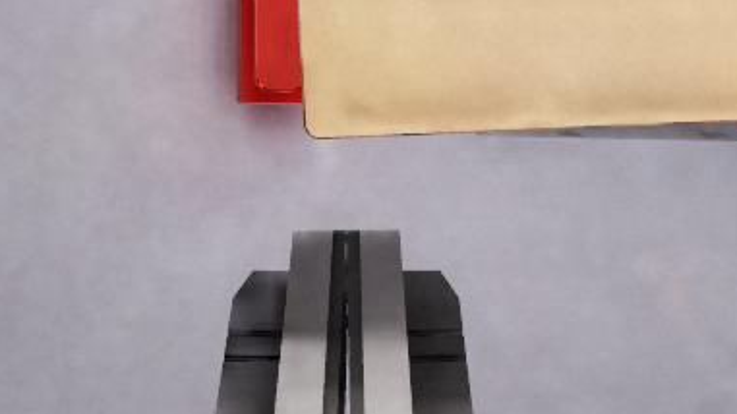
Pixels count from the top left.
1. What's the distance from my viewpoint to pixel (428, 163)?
approx. 268 mm
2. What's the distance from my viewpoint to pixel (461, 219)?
approx. 271 mm
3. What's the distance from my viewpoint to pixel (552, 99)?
approx. 103 mm
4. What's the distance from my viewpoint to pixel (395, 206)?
approx. 268 mm
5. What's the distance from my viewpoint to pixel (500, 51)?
approx. 102 mm
